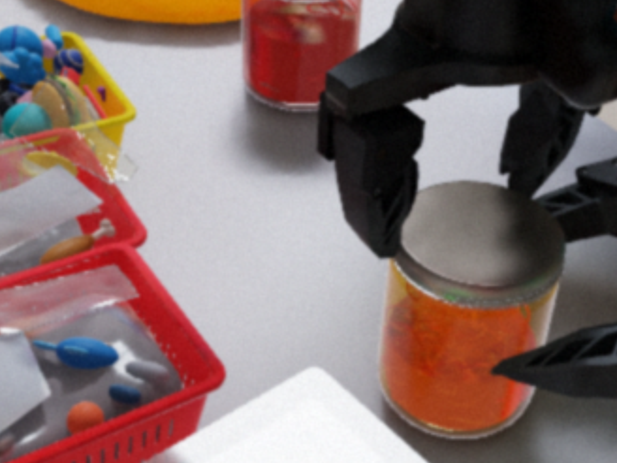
Q1. Estimate the camera's range to the glass jar at pixel (322, 38). I need it in cm. Answer in a sentence.
A1. It's roughly 74.5 cm from the lens.

Q2. Is the point at (258, 143) at a shallower depth than the point at (258, 270)? True or false?
A2. false

Q3. Roughly how much farther back than the point at (341, 74) is the point at (44, 258)? I need it in cm. Answer in a sentence.
A3. The point at (44, 258) is 13.8 cm farther back.

Q4. Relative to the camera, is the point at (595, 61) farther off than the point at (224, 200)? True or false?
A4. false

Q5. Tell me if the point at (134, 196) is beyond 200 cm from the camera. True or false?
A5. false

